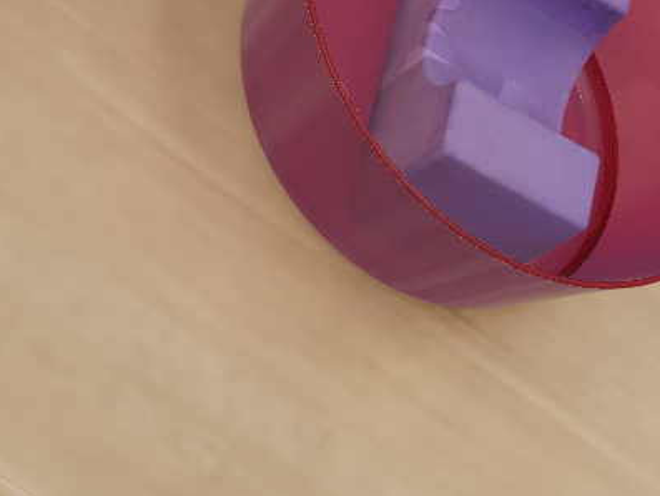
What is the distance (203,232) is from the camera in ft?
1.668

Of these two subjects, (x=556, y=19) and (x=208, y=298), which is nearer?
(x=208, y=298)

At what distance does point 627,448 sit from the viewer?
0.549 metres

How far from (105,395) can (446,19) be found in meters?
0.115

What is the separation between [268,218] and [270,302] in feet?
0.061

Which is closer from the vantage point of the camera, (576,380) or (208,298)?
(208,298)

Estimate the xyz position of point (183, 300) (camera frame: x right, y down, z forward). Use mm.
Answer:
(-29, 11, 500)

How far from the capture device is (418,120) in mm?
514

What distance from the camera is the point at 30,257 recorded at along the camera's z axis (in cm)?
48.4

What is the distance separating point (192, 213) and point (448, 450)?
0.242ft

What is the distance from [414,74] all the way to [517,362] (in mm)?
67

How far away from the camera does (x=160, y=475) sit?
482 mm

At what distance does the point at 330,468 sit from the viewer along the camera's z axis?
0.504 meters

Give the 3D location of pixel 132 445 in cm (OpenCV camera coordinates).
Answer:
(-3.8, 3.8, 48.1)

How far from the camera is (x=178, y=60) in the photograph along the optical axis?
1.708 ft

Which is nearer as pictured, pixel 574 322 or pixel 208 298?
pixel 208 298

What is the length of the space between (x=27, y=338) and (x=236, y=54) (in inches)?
3.44

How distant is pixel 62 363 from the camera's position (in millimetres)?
480

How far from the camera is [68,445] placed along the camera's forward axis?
474mm

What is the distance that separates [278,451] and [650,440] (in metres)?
0.098

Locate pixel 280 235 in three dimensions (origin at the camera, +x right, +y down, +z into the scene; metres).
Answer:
(-0.010, -0.003, 0.518)
